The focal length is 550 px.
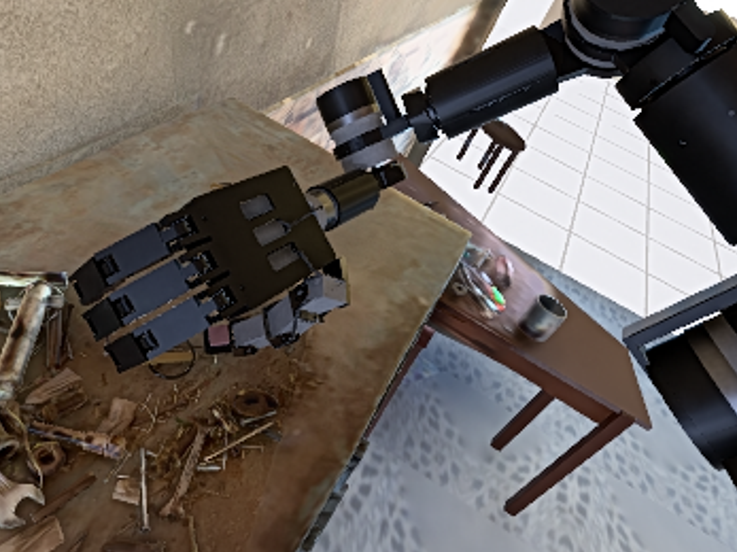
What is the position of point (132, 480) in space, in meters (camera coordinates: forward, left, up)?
(0.445, 0.203, -0.174)

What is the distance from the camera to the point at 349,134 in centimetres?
64.2

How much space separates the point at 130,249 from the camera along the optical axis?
1.375ft

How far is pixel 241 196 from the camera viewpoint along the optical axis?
481 mm

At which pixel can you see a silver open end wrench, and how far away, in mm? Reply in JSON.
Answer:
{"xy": [7, 506], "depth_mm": 390}

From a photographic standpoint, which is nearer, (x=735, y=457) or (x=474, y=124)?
(x=735, y=457)

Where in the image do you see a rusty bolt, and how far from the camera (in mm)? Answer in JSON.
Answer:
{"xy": [105, 442], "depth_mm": 444}

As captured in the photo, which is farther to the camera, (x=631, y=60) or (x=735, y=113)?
(x=631, y=60)

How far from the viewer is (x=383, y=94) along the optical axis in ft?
2.131

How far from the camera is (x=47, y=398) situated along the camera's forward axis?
0.464m

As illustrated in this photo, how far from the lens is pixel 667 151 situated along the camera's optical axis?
1.736 feet

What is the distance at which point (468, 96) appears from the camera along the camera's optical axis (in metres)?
0.607

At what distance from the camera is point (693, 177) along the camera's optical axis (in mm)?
520

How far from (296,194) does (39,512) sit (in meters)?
0.349

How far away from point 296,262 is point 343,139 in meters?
0.208

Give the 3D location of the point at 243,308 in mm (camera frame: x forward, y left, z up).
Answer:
(454, 109, -28)

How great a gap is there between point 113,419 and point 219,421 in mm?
97

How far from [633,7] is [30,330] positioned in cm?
59.4

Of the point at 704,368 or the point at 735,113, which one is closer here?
the point at 735,113
